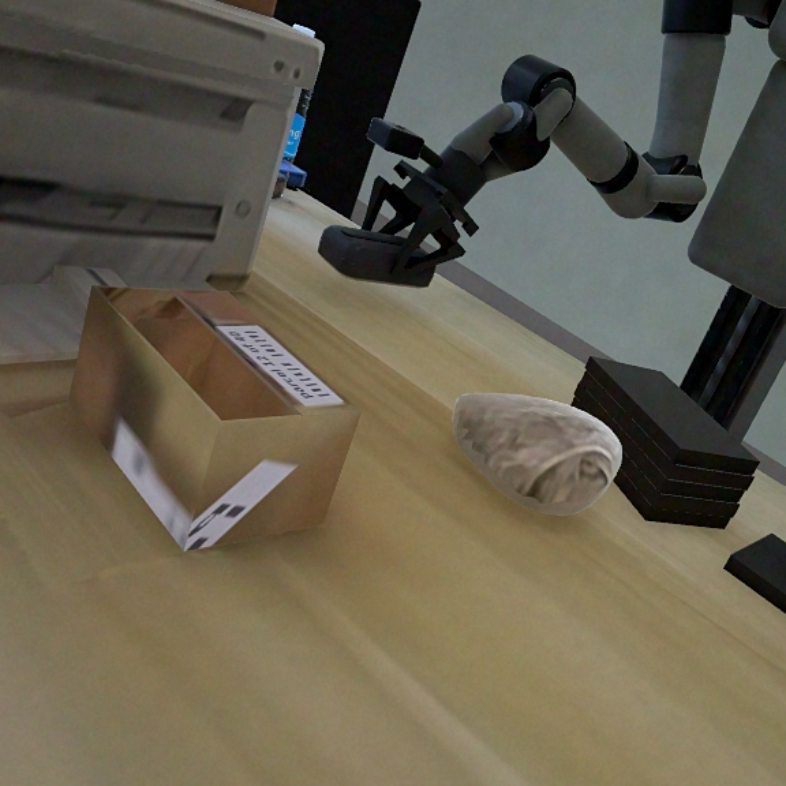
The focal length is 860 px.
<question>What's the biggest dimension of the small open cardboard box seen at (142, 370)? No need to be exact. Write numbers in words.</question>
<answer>nineteen centimetres</answer>
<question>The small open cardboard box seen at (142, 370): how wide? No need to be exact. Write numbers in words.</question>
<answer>thirteen centimetres</answer>
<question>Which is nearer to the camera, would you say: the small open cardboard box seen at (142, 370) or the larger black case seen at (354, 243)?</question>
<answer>the small open cardboard box</answer>
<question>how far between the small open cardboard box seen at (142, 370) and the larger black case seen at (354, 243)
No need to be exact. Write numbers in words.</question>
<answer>forty-one centimetres</answer>
